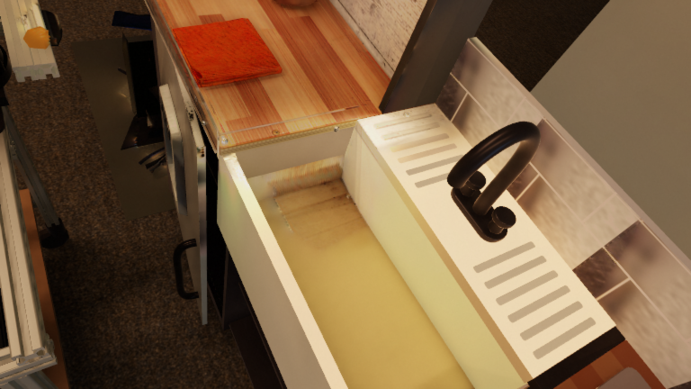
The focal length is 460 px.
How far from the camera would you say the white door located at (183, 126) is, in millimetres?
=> 554 mm
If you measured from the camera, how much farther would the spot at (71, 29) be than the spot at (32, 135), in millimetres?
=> 230 mm
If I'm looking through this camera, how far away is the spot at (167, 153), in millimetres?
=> 739 mm
